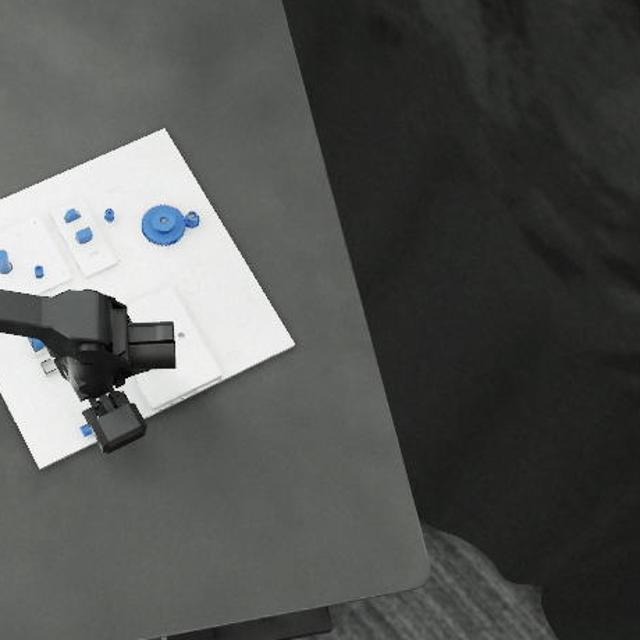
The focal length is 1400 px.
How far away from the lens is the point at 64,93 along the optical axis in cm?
203.9

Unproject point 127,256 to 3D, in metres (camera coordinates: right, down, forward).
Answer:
(-0.268, -0.088, 1.938)

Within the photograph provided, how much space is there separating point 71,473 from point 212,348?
256mm

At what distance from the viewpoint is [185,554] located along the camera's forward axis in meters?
1.785

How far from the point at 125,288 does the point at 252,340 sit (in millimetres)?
189

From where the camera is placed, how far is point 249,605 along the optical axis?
1.769m

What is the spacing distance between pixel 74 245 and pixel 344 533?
541 mm

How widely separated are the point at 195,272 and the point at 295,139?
265 mm

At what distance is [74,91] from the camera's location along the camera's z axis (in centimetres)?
204.3

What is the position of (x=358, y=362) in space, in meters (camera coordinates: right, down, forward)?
(0.051, 0.058, 1.922)

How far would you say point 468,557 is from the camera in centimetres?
260.4

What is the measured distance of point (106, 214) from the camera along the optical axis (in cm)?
193.1

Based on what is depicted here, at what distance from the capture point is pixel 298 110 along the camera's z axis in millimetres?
2074

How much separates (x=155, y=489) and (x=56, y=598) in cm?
18.9

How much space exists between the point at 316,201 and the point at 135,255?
0.901ft

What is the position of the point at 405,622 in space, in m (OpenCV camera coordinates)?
(0.152, 0.542, 2.541)

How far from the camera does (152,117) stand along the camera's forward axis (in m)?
2.040

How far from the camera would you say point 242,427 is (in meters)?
1.863
